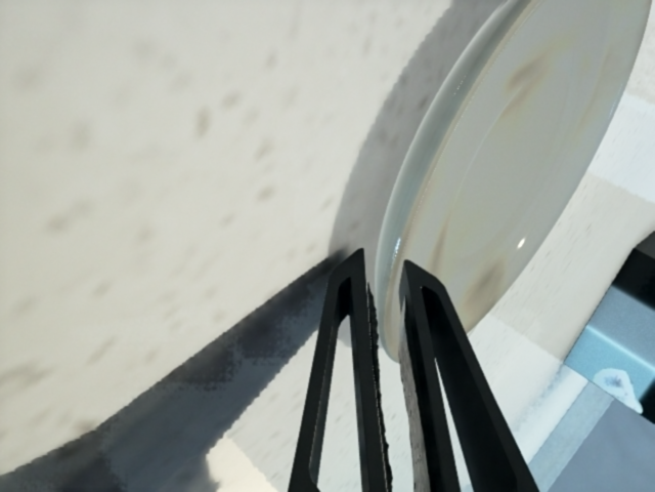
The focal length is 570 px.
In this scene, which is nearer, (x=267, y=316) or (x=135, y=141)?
(x=135, y=141)

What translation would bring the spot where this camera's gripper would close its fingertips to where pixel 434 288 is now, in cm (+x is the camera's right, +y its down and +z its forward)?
(0.8, 0.0, -0.9)

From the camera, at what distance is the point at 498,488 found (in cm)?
9.1

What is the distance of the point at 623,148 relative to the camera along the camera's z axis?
26.1 cm

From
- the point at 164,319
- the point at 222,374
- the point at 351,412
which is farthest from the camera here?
the point at 351,412

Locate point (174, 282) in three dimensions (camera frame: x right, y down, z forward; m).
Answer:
(-0.024, 0.006, 0.090)

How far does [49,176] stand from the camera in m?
0.07

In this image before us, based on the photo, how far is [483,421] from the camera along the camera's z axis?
9.5cm

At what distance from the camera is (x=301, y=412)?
0.501ft

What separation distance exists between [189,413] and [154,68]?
0.07 meters

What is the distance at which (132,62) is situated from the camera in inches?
2.56

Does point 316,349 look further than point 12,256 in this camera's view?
Yes

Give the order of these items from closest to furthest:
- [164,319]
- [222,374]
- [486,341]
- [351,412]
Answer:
[164,319]
[222,374]
[351,412]
[486,341]

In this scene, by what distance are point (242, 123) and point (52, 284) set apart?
3.3 cm

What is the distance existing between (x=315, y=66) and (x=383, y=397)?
0.449 feet

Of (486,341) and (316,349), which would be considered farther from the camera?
(486,341)

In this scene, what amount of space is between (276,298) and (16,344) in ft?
0.16

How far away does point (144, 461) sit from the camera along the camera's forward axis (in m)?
0.11

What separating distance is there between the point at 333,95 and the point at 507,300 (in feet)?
0.60

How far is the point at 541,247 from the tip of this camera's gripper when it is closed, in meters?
0.15

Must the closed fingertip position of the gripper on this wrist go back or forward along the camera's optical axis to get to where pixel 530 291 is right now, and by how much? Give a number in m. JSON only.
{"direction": "forward", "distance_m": 0.153}

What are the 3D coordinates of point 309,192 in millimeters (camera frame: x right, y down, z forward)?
(-3, -10, 103)

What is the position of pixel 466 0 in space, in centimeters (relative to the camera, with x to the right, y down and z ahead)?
(2.6, -4.6, 10.7)

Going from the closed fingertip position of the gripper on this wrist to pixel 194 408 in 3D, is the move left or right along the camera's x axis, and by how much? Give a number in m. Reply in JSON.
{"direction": "left", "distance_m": 0.040}

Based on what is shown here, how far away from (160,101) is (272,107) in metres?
0.02

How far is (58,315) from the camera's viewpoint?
76 millimetres

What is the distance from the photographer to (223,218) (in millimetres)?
90
